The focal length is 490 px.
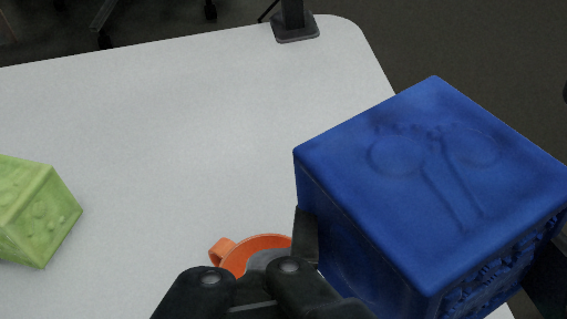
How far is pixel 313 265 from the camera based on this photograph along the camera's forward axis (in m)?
0.125

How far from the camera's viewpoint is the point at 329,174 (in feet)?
0.418

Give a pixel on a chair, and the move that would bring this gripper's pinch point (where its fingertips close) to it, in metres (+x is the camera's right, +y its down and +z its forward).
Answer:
[105, 42], offset (-0.647, -0.419, 1.501)

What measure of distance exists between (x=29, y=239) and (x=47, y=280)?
0.106ft

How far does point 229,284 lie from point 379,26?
1.682 metres

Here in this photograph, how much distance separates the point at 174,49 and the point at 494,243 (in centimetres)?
46.7

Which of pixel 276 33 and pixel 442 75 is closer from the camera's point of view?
pixel 276 33

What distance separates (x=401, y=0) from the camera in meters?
1.784

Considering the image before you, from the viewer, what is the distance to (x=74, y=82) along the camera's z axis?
0.499 meters

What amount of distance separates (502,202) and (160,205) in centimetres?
30.2

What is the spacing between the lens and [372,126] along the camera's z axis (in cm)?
14.0

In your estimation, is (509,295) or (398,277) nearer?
(398,277)

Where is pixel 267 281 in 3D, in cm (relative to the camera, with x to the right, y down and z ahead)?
(-0.4, 2.9, 11.5)

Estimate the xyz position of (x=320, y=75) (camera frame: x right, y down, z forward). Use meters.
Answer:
(0.036, -0.081, 0.475)

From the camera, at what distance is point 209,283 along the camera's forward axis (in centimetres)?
11.0

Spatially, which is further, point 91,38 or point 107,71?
point 91,38

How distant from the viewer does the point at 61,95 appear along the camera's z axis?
486mm

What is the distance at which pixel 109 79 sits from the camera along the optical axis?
1.634ft
